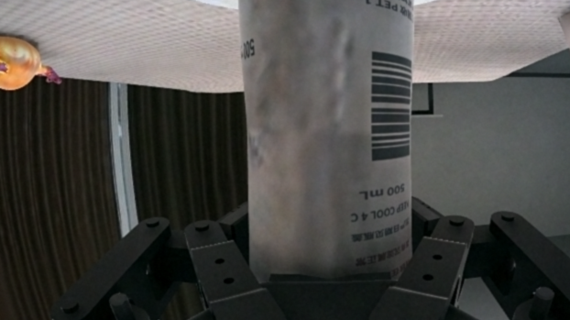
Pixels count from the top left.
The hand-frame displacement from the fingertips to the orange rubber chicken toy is 22.0 cm to the left, 7.0 cm up and 3.0 cm forward.
